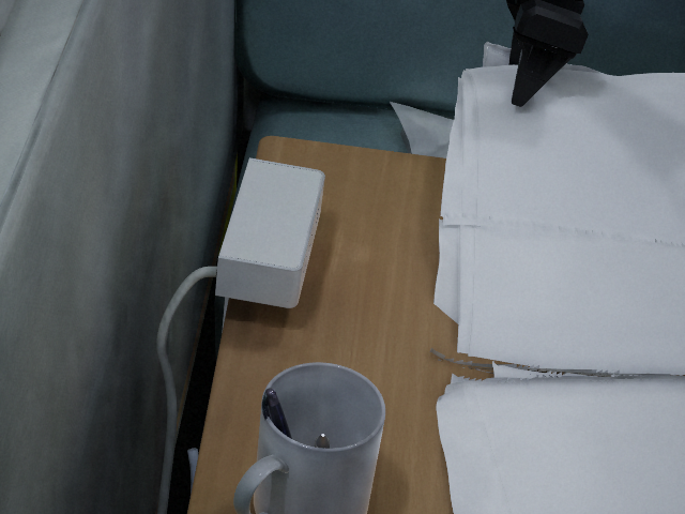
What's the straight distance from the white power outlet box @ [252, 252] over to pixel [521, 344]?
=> 0.8 feet.
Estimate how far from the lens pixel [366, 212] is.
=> 5.3 feet.
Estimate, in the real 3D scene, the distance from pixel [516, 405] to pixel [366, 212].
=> 0.9 feet.
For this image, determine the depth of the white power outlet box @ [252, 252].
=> 4.7 feet.
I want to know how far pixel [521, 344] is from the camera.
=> 4.9 feet.
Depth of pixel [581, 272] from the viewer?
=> 5.0 feet.
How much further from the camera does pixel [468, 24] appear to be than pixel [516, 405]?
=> 2.3 feet.
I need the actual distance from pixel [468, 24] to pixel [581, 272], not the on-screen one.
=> 2.2 feet.
